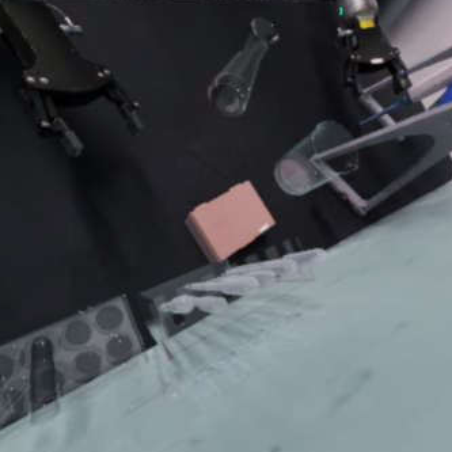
[request] Report the depth value at the pink pipette tip box at (238, 219). Tell me briefly.
[reply] 38.7 cm from the camera.
[request] What distance is there between the pink pipette tip box at (238, 219) and the clear glass tube at (42, 350)? Tell me briefly.
[reply] It comes to 27.7 cm.
[request] Could you tell me the width of the pink pipette tip box at (238, 219)? Tell me briefly.
[reply] It's about 8.4 cm across.
[request] Not the length, the width: how wide is the clear glass beaker? Tell me briefly.
[reply] About 8.2 cm.
[request] How long is it, the pink pipette tip box at (238, 219)? Tell me briefly.
[reply] around 12.3 cm
[request] What's the camera depth reading for the clear glass beaker? Tell me briefly.
[reply] Around 39.5 cm.
